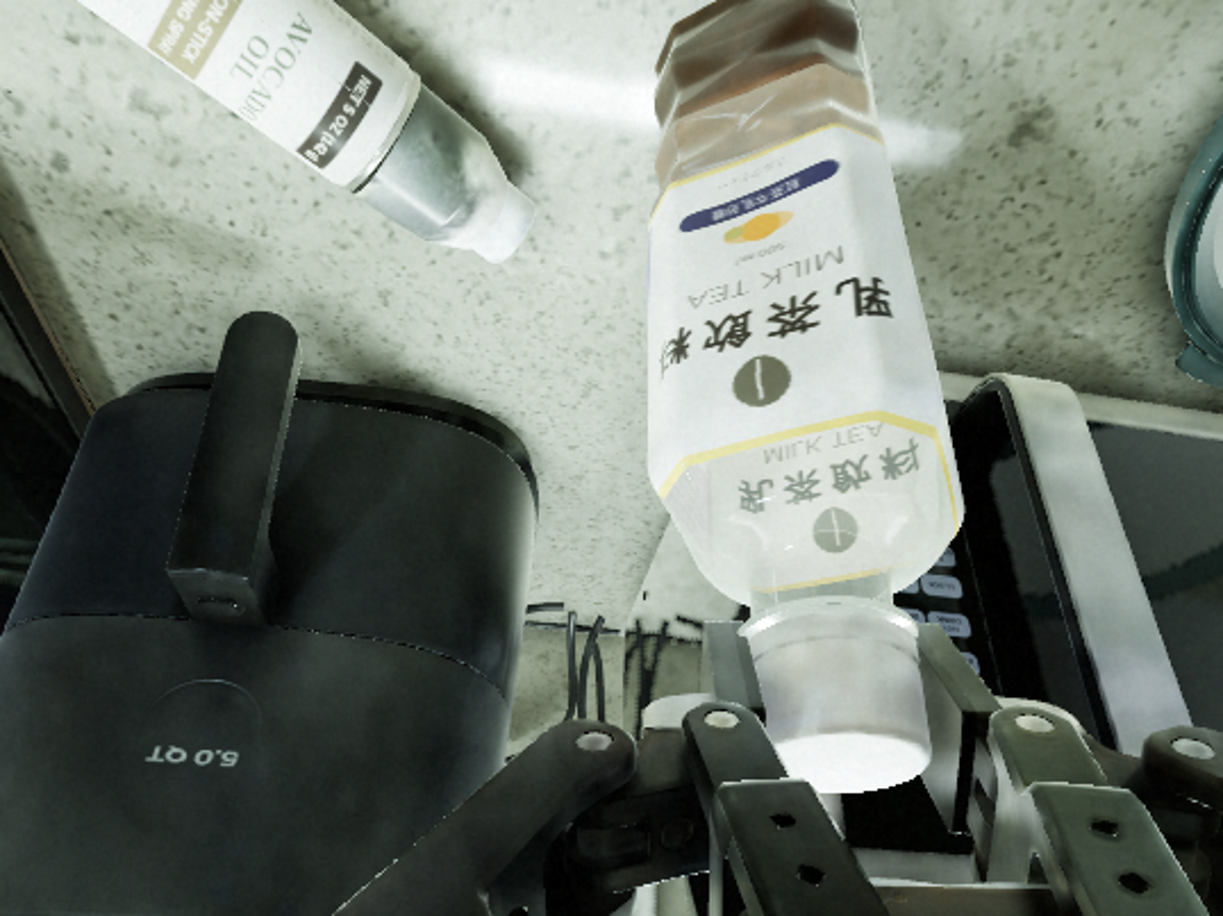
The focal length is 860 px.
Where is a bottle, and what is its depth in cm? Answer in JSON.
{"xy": [835, 403], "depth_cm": 15.4}
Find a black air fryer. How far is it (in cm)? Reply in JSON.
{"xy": [294, 621], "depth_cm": 40.2}
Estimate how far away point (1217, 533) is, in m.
0.398
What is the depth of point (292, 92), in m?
0.294
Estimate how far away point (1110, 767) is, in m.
0.122
